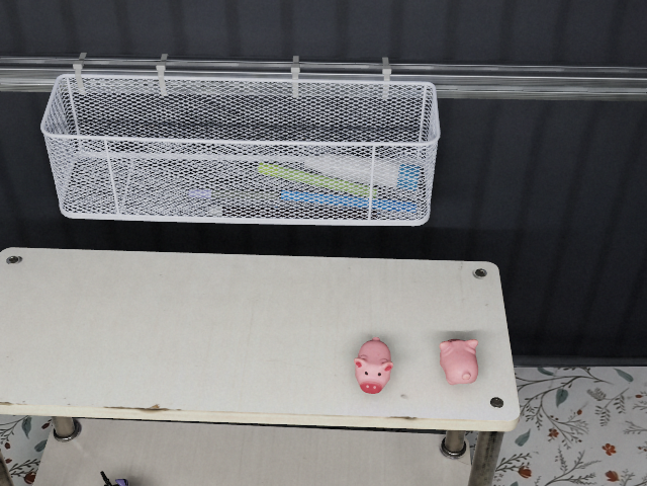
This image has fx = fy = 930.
The camera sees the pink toy near 454,350 at a depth of 796 millimetres.
Measured from the camera, the surface at 510,258 is 1186 millimetres away.
The distance of the pink toy near 454,350 from the white mesh basket near 435,124 is about 251 millimetres.
The z-distance from the camera to the white mesh basket near 435,124 is 930 millimetres.
